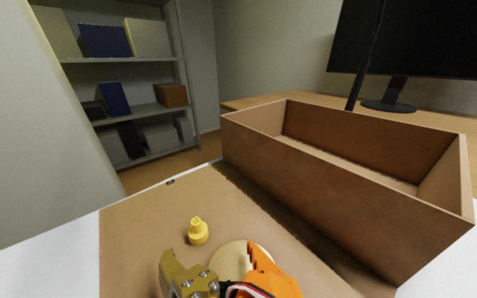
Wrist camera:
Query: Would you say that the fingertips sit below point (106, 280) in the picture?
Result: no
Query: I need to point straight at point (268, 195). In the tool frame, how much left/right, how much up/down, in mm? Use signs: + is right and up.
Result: (55, 24)
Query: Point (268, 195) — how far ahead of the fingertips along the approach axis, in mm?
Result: 100
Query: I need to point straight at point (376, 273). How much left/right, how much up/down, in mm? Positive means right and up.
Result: (152, -36)
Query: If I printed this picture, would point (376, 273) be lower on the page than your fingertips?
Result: yes
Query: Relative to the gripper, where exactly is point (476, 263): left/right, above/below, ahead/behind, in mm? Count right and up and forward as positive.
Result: (272, -31, 15)
